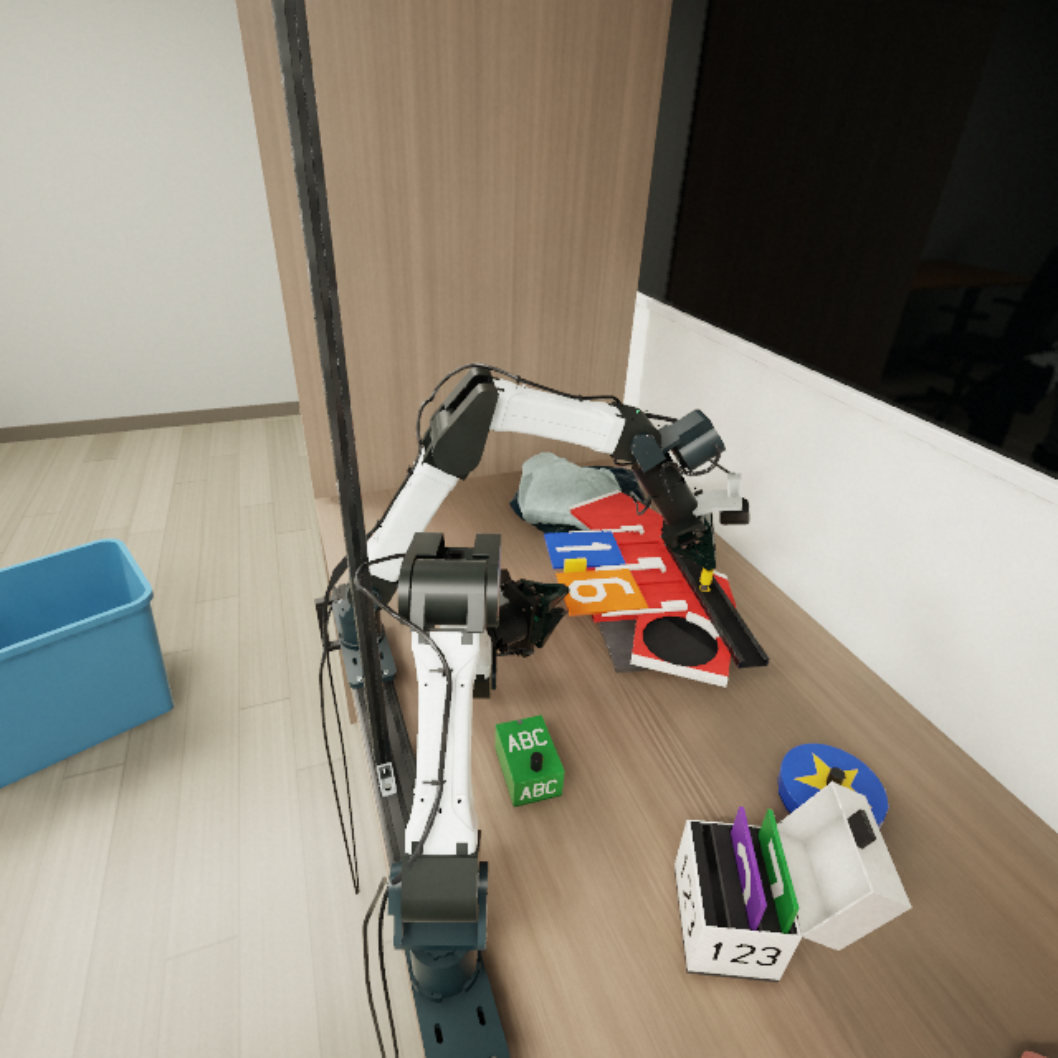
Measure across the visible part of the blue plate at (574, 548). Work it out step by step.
True size ≈ 12.1 cm
Edge pixels: (548, 551), (617, 548)
Size in the image = √((617 − 548)² + (551 − 548)²) = 69 px
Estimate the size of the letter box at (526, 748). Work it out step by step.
True size ≈ 10.6 cm
Edge pixels: (517, 719), (542, 799)
Size in the image = √((542 − 517)² + (799 − 719)²) = 84 px
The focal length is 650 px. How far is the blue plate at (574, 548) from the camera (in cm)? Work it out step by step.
Distance = focal length × true size / size in the image = 650 × 12.1 / 69 = 114.0 cm
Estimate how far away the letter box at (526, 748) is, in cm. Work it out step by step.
Distance = focal length × true size / size in the image = 650 × 10.6 / 84 = 82.0 cm
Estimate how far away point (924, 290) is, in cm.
88.5
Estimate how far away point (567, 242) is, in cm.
137.8
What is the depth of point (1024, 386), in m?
0.786
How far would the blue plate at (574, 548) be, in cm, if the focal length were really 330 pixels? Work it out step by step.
Distance = focal length × true size / size in the image = 330 × 12.1 / 69 = 57.9 cm
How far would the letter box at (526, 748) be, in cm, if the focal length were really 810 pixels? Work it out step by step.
Distance = focal length × true size / size in the image = 810 × 10.6 / 84 = 102.2 cm
